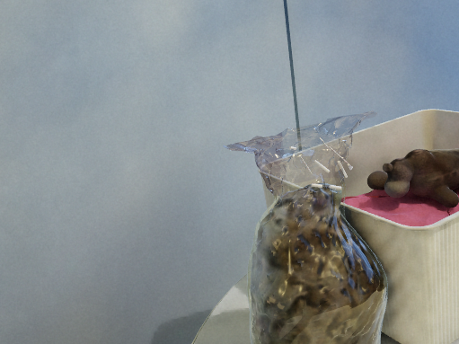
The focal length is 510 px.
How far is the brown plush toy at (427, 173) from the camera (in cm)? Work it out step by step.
Real size ≈ 6.7 cm
Edges: (427, 150), (428, 197)
Size in the image = sqrt((428 - 427)^2 + (197 - 150)^2) = 47 px
Depth = focal length * real size / size in the image = 510 * 6.7 / 47 = 72.7 cm
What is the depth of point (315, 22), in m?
1.208
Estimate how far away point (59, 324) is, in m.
0.834
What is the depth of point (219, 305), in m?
0.708
